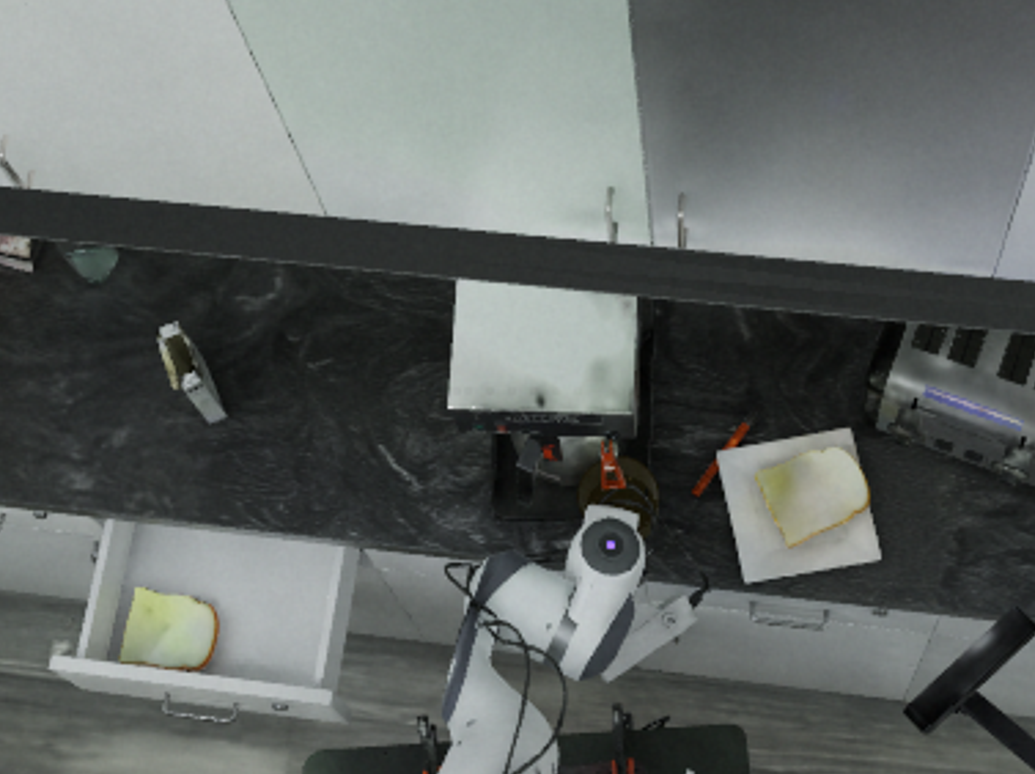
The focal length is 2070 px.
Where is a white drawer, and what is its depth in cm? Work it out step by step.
Pixel: (273, 583)
Endpoints: (85, 611), (345, 641)
Size in pixels = sqrt((345 - 85)^2 + (641 - 611)^2) = 262 px
Real size ≈ 36.7 cm
Distance from the camera = focal length * real size / size in pixels = 2070 * 36.7 / 262 = 290.0 cm
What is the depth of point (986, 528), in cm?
274.2
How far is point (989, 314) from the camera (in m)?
0.757
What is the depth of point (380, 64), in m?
2.110
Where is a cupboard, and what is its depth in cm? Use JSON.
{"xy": [792, 20], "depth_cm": 190.0}
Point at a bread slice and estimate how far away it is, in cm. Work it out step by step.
Pixel: (792, 492)
Endpoints: (771, 511), (861, 469)
Size in pixels = sqrt((861 - 771)^2 + (511 - 469)^2) = 99 px
Real size ≈ 13.2 cm
Distance from the camera = focal length * real size / size in pixels = 2070 * 13.2 / 99 = 276.0 cm
